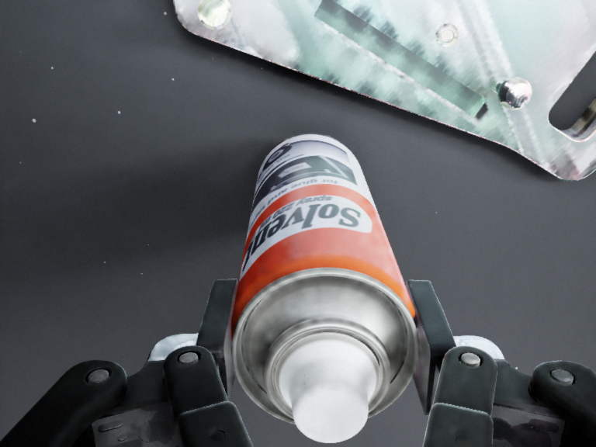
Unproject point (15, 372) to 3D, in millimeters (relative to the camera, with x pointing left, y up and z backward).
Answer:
(183, -96, -363)

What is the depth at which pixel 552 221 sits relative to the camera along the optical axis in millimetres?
318

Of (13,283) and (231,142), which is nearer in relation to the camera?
(231,142)

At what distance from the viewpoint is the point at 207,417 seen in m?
0.10

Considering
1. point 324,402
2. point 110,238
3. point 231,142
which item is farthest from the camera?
point 110,238

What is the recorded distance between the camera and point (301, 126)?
0.30 m

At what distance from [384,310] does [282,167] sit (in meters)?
0.10

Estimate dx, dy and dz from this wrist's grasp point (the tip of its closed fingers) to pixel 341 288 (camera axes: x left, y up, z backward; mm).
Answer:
(-4, 8, 35)

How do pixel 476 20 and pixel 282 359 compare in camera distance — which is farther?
pixel 476 20

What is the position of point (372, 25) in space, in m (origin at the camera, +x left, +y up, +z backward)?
(-0.034, 0.089, -0.255)

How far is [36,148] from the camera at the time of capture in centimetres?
30.2

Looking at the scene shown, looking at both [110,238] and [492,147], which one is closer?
[492,147]

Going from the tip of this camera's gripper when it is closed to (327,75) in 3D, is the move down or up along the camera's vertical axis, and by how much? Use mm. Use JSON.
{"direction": "up", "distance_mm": 94}

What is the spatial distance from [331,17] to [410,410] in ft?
0.84

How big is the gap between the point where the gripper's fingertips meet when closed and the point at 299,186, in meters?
0.04

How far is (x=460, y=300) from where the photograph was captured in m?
0.34

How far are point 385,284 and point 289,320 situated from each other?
0.088 ft

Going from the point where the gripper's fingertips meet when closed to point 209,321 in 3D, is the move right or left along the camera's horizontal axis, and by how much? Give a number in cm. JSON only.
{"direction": "left", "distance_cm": 3.0}

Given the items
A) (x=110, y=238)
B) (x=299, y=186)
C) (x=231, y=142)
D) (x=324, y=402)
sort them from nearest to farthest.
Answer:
(x=324, y=402) → (x=299, y=186) → (x=231, y=142) → (x=110, y=238)

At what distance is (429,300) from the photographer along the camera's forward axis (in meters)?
0.16

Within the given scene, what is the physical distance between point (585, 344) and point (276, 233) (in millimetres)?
273

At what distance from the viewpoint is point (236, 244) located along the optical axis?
1.065 feet

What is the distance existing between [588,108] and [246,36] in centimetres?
17.8

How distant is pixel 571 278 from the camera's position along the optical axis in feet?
1.09

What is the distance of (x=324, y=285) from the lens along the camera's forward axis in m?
0.14

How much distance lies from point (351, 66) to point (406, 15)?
3.3 centimetres

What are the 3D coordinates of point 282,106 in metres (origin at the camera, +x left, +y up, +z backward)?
(0.008, 0.061, -0.292)
